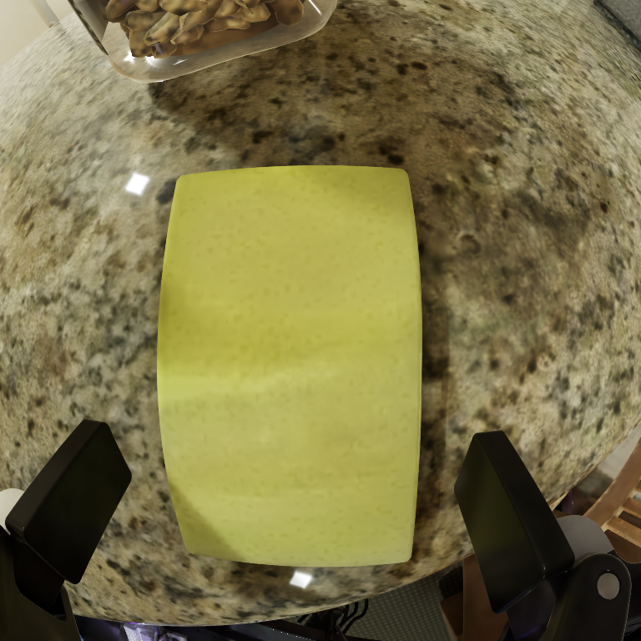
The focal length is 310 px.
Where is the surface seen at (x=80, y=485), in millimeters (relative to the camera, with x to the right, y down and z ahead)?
(-52, 36, 47)

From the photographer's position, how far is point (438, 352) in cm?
9.0

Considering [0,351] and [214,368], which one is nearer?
[214,368]

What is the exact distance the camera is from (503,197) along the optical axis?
0.096 m

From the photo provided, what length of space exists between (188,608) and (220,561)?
3.6 cm

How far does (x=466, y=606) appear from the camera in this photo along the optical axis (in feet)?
2.008

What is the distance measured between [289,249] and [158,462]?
0.260 ft

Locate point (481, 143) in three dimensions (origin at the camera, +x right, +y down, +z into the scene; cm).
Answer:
(6.4, -7.0, 9.9)

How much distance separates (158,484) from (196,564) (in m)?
0.034

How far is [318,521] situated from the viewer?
0.069 meters

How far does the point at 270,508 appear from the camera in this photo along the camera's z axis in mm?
69

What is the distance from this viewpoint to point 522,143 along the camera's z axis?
0.099 m

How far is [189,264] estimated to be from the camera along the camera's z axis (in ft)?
0.237

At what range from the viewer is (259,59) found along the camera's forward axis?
4.11 inches

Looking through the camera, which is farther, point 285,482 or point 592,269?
point 592,269

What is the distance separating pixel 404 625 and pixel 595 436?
1576 mm

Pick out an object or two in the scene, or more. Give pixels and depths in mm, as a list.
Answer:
- yellow green sponge (265, 456): 69 mm
